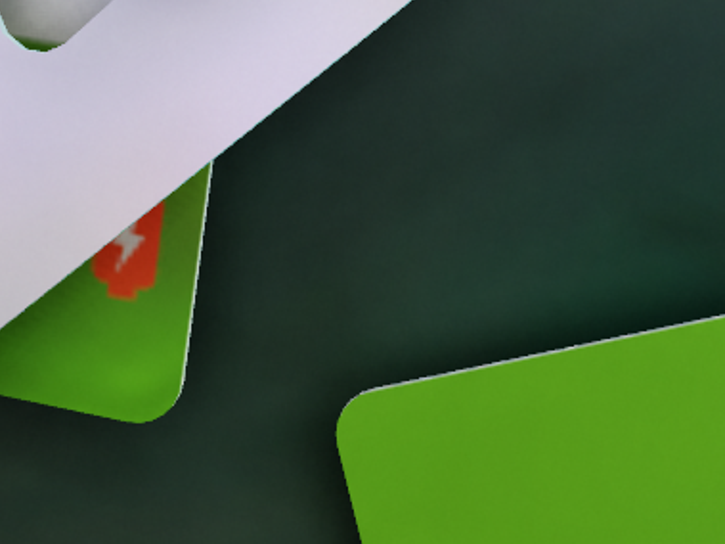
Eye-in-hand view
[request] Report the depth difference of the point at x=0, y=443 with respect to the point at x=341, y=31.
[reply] Looks like 4.4 cm.
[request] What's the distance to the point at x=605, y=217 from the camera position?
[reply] About 10.2 cm.
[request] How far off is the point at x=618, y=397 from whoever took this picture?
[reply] It's roughly 9.2 cm from the lens.
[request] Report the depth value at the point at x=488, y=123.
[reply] I'd estimate 10.0 cm.
